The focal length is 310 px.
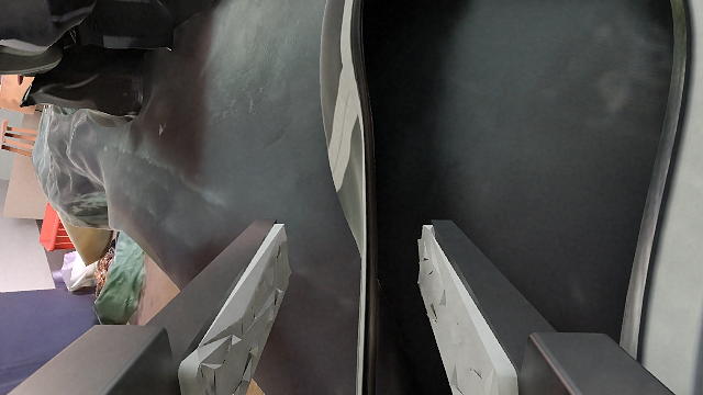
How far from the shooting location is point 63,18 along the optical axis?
0.578 ft

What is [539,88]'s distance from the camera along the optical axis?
90 millimetres

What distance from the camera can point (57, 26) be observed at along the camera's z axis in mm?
174

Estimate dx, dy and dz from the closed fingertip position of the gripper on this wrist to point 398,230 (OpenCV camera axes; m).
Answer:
(0.016, -0.001, 0.040)

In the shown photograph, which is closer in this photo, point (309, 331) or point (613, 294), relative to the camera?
point (613, 294)

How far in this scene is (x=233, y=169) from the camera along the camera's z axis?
7.01 inches

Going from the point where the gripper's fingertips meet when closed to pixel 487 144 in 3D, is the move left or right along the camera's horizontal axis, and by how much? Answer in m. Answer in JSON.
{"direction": "right", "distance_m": 0.042}

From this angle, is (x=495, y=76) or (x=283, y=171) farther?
(x=283, y=171)

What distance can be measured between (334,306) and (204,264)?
0.322 ft

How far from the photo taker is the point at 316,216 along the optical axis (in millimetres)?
135

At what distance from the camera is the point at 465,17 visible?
0.107 meters

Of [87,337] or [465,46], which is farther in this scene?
[465,46]

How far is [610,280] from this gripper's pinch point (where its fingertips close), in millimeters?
62

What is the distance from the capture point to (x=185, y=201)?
0.204 meters

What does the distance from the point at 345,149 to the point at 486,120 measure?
4.5 cm

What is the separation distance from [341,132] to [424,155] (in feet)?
0.101

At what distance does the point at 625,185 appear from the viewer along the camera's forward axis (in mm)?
76

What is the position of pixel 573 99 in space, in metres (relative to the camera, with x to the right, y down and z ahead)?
(0.060, -0.027, 0.085)

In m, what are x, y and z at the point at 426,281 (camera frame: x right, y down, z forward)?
(0.015, 0.016, 0.061)

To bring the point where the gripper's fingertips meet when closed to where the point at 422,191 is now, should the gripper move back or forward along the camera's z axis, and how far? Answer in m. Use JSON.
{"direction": "forward", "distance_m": 0.037}

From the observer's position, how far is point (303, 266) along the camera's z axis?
0.440 feet

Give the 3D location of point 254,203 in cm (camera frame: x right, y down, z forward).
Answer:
(-5.1, 0.3, 16.2)

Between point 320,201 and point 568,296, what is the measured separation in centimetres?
9.2

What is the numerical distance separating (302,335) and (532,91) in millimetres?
120

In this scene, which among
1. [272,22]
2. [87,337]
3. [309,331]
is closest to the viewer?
[87,337]

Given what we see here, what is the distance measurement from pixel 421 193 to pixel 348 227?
0.033 metres

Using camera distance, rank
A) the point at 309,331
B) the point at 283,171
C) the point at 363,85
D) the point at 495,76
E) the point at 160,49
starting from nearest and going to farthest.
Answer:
1. the point at 363,85
2. the point at 495,76
3. the point at 309,331
4. the point at 283,171
5. the point at 160,49
